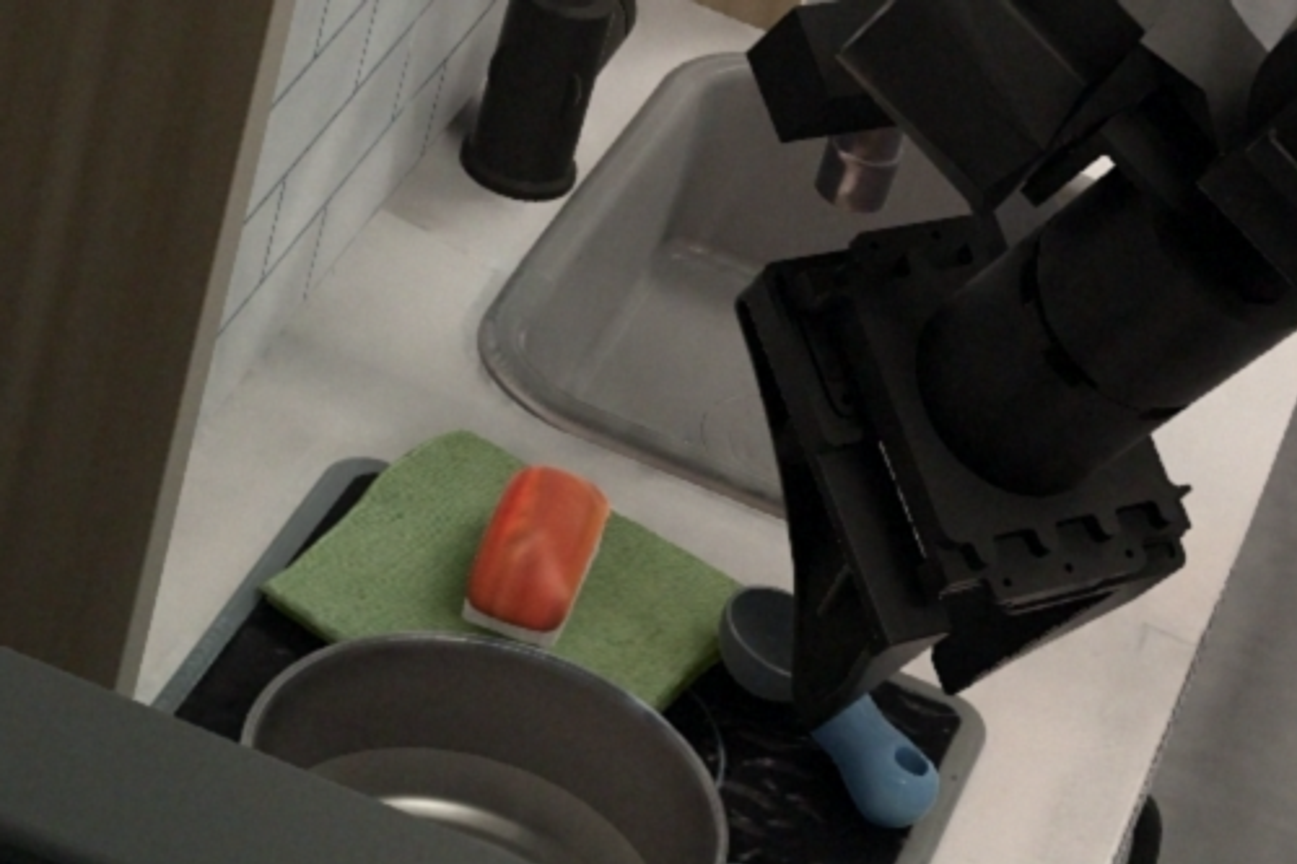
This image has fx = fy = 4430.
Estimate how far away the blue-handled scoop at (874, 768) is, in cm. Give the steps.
Physical span ≈ 2.1 cm
Opposite edges: (847, 788), (912, 743)
Span in pixels = sqrt((912 - 847)^2 + (788 - 743)^2) = 79 px
Distance from the camera = focal length * physical span / span in pixels = 4430 * 2.1 / 79 = 117.8 cm
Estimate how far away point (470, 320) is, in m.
1.318
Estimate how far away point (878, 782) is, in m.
1.167
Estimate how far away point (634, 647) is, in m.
1.192
